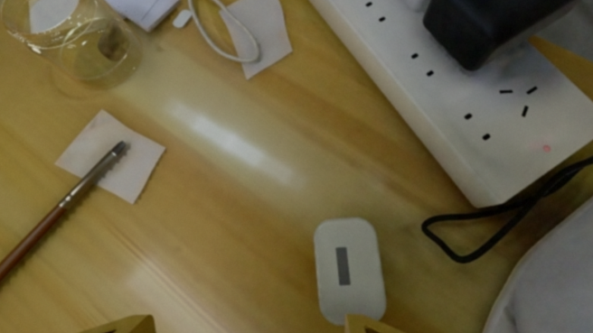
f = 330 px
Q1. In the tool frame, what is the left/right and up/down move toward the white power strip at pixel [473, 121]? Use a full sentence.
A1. To aim the arm at the white power strip at pixel [473, 121], jog it 97 mm right and 37 mm up.

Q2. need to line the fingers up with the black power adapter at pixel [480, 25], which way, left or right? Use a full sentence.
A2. From the hand's current position, the black power adapter at pixel [480, 25] is to the right.

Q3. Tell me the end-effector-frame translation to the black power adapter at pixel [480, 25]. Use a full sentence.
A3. The gripper should go 89 mm right, 81 mm up and 75 mm forward.

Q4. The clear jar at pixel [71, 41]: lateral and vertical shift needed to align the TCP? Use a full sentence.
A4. The in-plane displacement between the gripper axis and the clear jar at pixel [71, 41] amounts to 110 mm left and 75 mm up.

